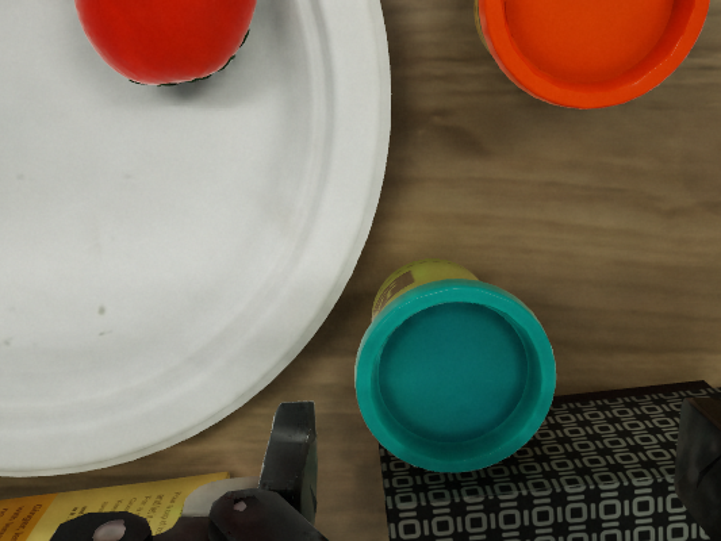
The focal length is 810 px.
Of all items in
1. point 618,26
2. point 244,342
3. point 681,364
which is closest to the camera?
point 618,26

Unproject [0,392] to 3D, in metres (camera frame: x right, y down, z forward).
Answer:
(-0.110, 0.037, 0.245)

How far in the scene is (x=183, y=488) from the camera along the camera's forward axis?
10.10 inches

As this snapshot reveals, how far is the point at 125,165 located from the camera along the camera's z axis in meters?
0.239

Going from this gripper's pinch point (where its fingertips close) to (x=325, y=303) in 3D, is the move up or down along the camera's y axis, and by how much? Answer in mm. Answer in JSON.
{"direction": "up", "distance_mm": 23}

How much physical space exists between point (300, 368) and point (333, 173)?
7.0 centimetres

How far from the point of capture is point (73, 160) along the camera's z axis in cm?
23.8

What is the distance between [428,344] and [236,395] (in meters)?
0.065

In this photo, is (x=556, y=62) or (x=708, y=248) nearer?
(x=556, y=62)

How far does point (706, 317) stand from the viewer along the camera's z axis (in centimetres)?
25.9

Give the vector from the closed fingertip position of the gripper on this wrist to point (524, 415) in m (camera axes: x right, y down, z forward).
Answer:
(0.015, 0.005, 0.037)

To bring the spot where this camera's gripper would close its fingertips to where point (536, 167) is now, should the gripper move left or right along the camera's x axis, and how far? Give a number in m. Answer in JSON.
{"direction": "right", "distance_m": 0.026}

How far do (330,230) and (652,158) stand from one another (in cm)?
10.1

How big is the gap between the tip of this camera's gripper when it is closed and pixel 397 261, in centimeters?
8.9

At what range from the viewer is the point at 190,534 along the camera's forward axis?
119mm

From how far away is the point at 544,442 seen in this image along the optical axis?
9.04 inches

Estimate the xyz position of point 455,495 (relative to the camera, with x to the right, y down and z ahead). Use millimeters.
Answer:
(24, 58, 207)

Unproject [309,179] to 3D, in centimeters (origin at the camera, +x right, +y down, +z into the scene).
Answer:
(-1.5, -2.6, 22.8)

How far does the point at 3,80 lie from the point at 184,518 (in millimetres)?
162

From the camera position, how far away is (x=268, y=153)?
240 millimetres

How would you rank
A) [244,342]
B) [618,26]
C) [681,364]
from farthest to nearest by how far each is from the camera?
[681,364] → [244,342] → [618,26]

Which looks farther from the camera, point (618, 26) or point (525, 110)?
point (525, 110)

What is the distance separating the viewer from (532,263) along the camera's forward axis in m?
0.253

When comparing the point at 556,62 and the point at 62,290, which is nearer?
the point at 556,62

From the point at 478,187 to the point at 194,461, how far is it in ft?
0.421

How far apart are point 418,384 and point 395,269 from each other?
5.3 cm

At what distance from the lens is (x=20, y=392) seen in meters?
0.245
